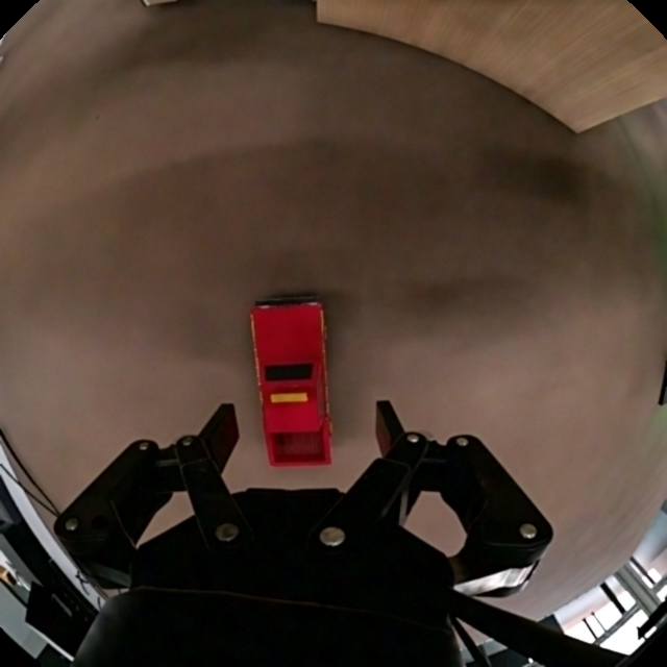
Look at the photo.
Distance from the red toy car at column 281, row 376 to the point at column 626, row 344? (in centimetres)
~35.8 centimetres
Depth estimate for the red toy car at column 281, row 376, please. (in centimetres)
~17.9 centimetres
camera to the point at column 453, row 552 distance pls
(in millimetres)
~271 millimetres
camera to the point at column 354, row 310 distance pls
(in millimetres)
~210 millimetres
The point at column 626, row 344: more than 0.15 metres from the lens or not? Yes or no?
yes
